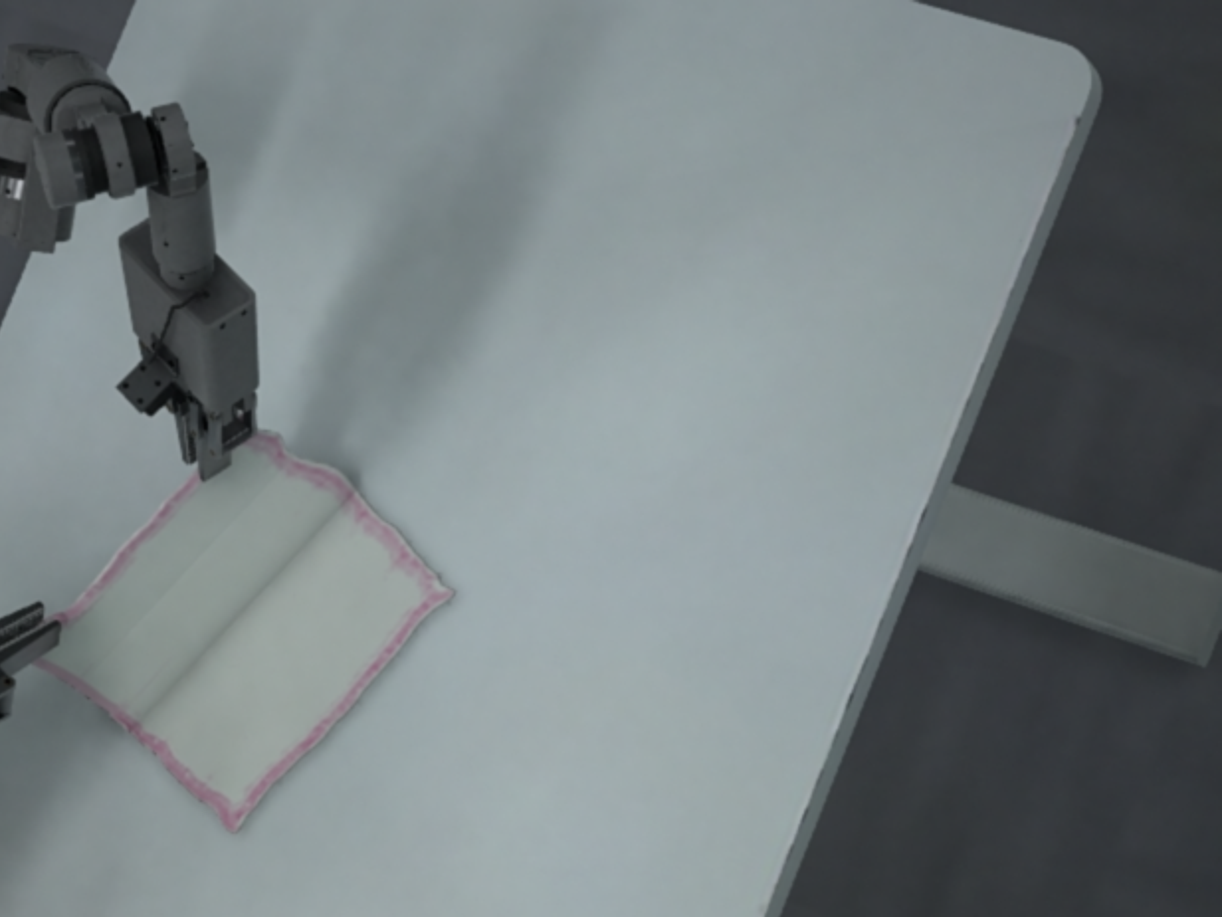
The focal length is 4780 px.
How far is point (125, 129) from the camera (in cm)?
291.4
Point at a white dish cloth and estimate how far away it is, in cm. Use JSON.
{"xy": [266, 607], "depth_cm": 329.6}
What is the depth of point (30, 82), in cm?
309.7
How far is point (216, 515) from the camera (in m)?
3.256
